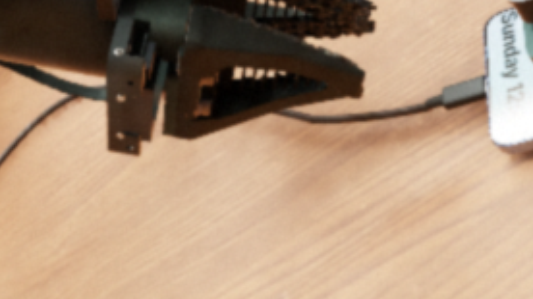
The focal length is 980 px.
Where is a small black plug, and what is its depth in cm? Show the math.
Position in the image: (456, 99)
Endpoints: (424, 105), (486, 86)
Apparent size = √((486 − 424)² + (105 − 86)²) = 65 px
True size ≈ 3.1 cm
Distance from the camera = focal length × true size ÷ apparent size = 980 × 3.1 ÷ 65 = 46.7 cm
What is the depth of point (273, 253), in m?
0.481
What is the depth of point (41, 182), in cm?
62.5
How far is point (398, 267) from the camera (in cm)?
43.5
